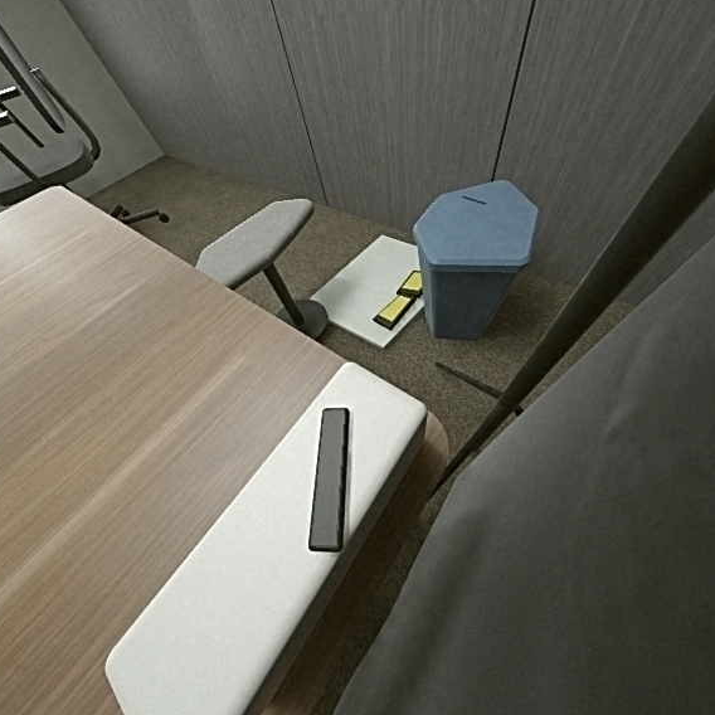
Estimate how far from the lens point x=419, y=424 is. 11.7 cm
Estimate how far the blue bin located at x=466, y=236 lies from the white box located at x=336, y=476 in the physical scene. 76.1 cm
farther from camera: the white board located at x=380, y=292 than point x=476, y=642? Return a boolean. true
Verify: the blue bin located at x=466, y=236 has smaller depth from the camera than the white box located at x=336, y=476. Return a boolean. false
What distance separates point x=64, y=533 from the camera? 17.6 cm
Which of point x=456, y=147 and point x=443, y=676 is at the front, depth-wise? point x=443, y=676
